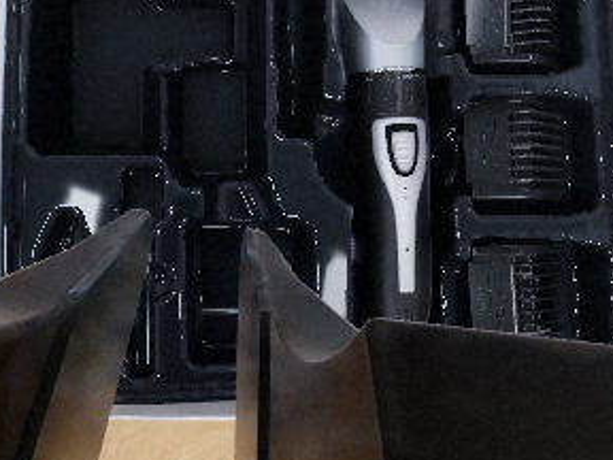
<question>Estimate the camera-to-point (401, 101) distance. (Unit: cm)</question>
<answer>25.0</answer>
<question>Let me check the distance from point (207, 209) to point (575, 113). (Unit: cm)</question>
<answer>16.9</answer>
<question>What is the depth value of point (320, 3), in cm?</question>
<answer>24.4</answer>
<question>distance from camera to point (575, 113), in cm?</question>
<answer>26.6</answer>
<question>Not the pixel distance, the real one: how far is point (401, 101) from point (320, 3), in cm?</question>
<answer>5.7</answer>
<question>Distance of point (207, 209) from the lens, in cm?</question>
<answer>23.5</answer>
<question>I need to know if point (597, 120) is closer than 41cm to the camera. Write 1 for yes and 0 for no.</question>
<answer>1</answer>
